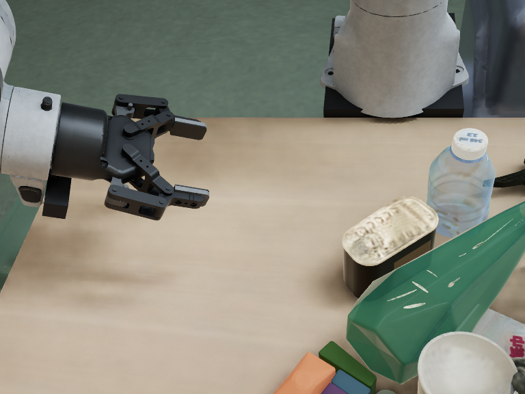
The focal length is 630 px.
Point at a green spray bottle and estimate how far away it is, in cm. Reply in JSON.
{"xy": [388, 340], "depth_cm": 53.8}
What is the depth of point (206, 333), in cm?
66.1
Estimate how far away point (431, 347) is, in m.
0.531
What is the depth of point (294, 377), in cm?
56.3
